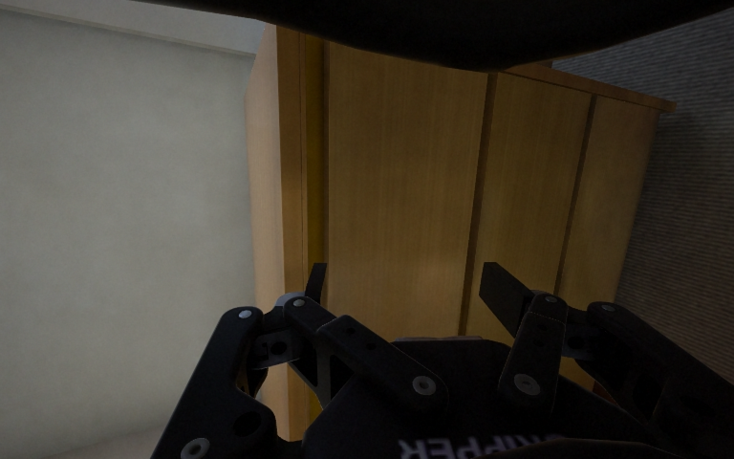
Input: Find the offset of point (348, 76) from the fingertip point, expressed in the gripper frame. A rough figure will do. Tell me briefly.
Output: Move 3 centimeters to the left, 13 centimeters up and 16 centimeters forward.
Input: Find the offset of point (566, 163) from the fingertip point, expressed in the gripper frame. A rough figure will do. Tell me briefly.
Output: Move 31 centimeters to the right, 3 centimeters up and 30 centimeters forward.
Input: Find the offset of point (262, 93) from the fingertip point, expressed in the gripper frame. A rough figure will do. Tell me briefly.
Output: Move 14 centimeters to the left, 12 centimeters up and 24 centimeters forward.
